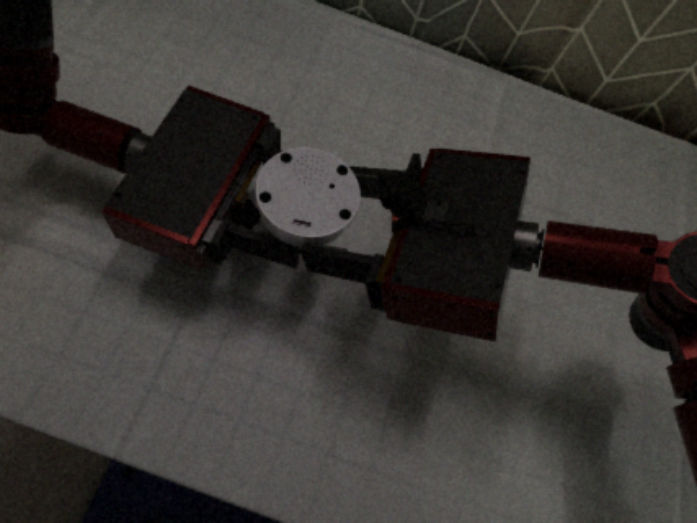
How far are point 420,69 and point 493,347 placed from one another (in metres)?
0.37

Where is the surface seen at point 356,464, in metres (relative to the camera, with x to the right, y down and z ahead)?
(0.007, 0.183, 0.501)

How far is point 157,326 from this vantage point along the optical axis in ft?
1.72

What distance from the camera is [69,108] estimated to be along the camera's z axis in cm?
49.0

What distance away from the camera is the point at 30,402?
47.7 cm

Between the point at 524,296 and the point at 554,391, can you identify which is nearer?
the point at 554,391

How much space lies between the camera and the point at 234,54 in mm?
678

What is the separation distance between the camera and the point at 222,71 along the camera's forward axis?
66.4 centimetres

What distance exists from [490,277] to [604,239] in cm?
8.5

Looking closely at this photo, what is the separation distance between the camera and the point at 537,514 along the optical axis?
510mm

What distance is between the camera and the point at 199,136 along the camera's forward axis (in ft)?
1.61

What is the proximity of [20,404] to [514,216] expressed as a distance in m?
0.44

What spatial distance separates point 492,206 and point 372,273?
10.6 cm

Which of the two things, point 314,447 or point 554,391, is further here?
point 554,391

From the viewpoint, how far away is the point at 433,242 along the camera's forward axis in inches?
16.30

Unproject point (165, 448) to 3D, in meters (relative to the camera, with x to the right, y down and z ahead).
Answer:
(-0.158, 0.161, 0.480)

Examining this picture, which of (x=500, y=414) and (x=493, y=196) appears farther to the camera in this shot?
(x=500, y=414)

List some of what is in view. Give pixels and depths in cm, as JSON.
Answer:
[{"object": "white battery cover", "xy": [283, 211], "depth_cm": 44.2}]
